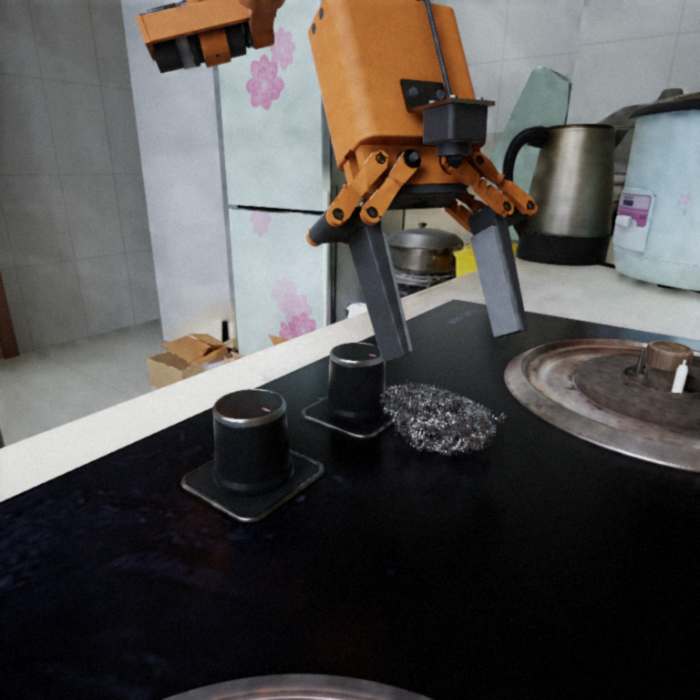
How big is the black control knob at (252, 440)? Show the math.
True size ~ 5.4 cm
Edges: (252, 389), (253, 496)
Size in pixels = sqrt((253 - 252)**2 + (496 - 389)**2) = 107 px
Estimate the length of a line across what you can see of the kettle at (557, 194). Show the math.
True size ~ 21.2 cm
Edges: (547, 253), (570, 124)
Size in pixels = sqrt((570 - 547)**2 + (253 - 124)**2) = 131 px
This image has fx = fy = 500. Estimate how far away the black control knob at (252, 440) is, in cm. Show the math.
Distance from the camera = focal length * true size / size in pixels = 500 * 5.4 / 107 = 25.2 cm
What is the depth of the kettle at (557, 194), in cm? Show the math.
Distance from the camera = focal length * true size / size in pixels = 500 * 21.2 / 131 = 80.9 cm
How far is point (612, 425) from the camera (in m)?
0.315
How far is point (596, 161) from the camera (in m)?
0.828
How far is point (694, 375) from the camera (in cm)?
37.3
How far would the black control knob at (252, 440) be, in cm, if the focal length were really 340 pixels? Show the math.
Distance from the camera = focal length * true size / size in pixels = 340 * 5.4 / 107 = 17.2 cm
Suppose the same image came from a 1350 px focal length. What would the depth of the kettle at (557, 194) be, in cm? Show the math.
Distance from the camera = focal length * true size / size in pixels = 1350 * 21.2 / 131 = 218.5 cm
